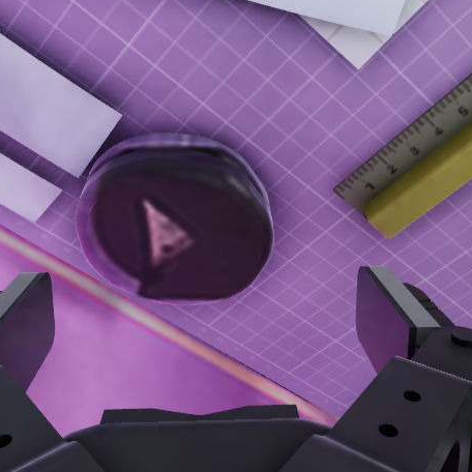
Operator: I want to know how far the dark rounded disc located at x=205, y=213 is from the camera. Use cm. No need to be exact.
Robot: about 16cm
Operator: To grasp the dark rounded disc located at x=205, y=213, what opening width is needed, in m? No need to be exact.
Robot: about 0.07m
